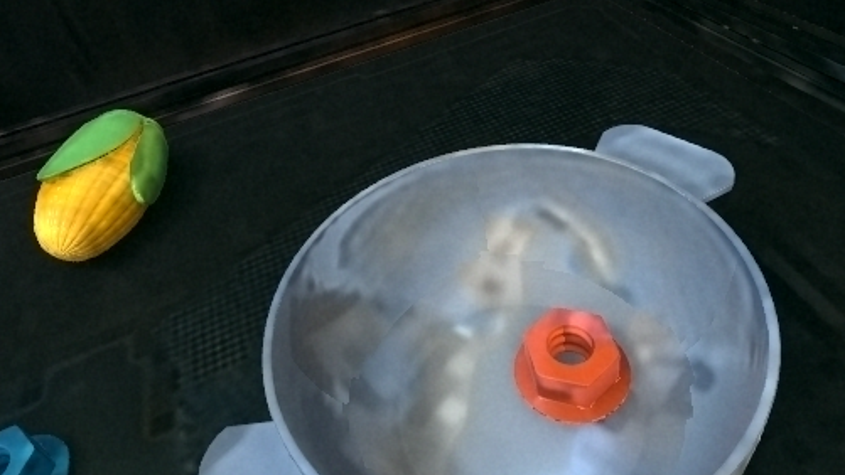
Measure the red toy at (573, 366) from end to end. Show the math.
Real size ≈ 3.0 cm
Edges: (524, 397), (615, 340)
Apparent size = √((615 - 524)² + (397 - 340)²) = 107 px
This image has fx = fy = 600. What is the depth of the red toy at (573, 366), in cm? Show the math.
Distance = focal length × real size / apparent size = 600 × 3.0 / 107 = 16.8 cm
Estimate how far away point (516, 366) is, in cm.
17.8
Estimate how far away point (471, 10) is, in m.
0.373
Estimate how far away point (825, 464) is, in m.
0.149
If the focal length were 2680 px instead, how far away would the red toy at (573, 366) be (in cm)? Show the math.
Distance = focal length × real size / apparent size = 2680 × 3.0 / 107 = 75.1 cm
